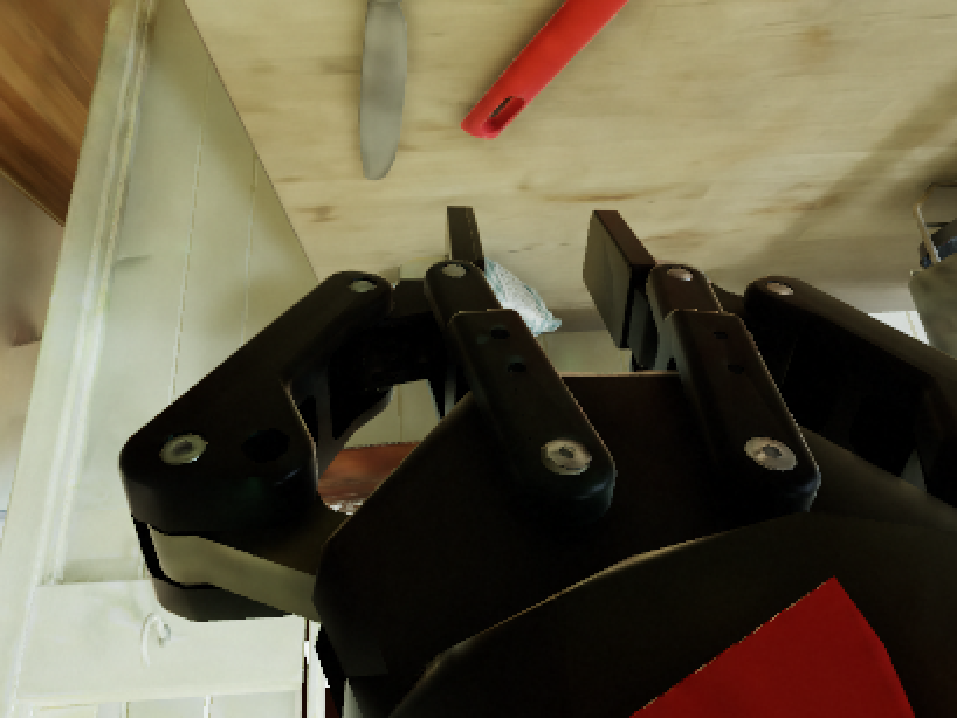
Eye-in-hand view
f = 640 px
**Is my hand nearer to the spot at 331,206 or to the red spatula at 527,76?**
The answer is the red spatula.

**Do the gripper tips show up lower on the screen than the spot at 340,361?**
No.

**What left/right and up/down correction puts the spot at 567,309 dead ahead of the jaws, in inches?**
Move 3.9 in right and 8.9 in down.

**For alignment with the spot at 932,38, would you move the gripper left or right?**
Going by the photo, right.

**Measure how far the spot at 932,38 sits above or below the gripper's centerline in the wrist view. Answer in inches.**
You need 1.3 in up.

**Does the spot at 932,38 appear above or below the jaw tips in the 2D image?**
In the 2D image, the spot at 932,38 is above the jaw tips.

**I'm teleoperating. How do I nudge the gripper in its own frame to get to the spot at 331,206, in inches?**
Move the gripper 3.3 in left, 2.8 in down and 8.1 in forward.

